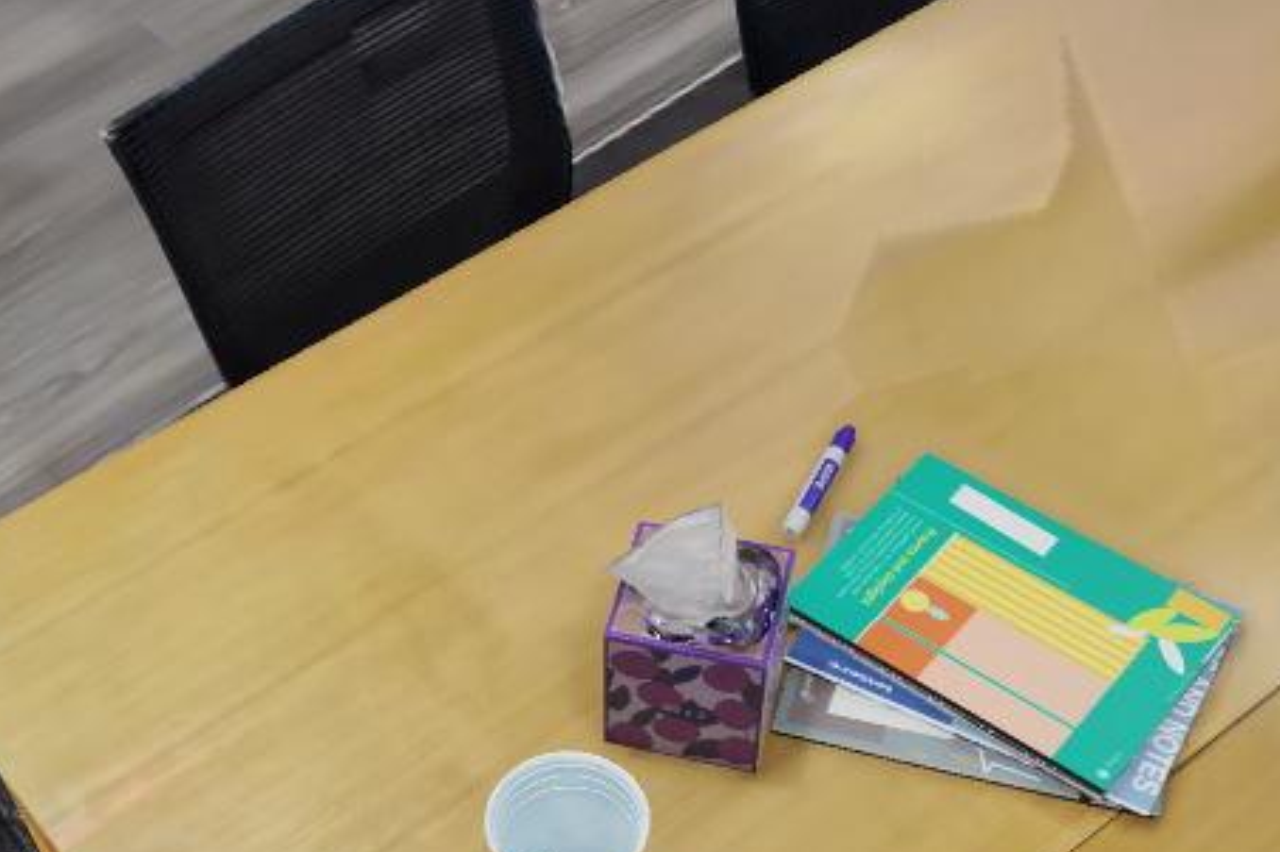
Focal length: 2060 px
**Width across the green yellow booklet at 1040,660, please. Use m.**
0.28 meters.

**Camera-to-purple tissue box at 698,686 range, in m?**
1.42 meters.

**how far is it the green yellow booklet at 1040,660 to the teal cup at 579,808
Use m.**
0.43 meters.

